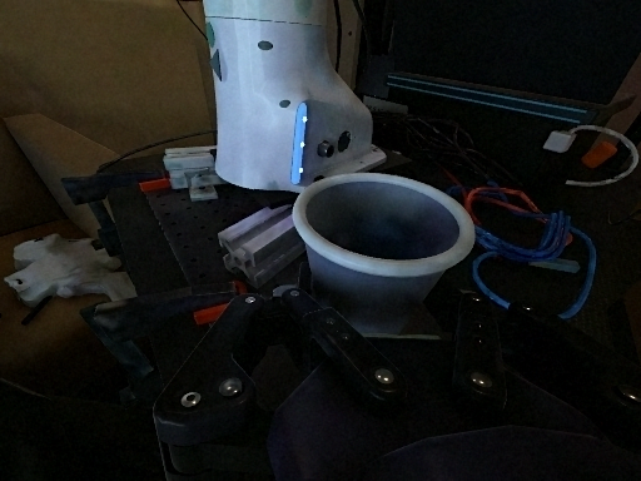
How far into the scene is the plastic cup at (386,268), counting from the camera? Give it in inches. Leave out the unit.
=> 3.9
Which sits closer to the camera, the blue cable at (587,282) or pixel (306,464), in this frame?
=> pixel (306,464)
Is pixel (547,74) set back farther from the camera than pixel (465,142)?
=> no
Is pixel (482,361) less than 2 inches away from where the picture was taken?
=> no
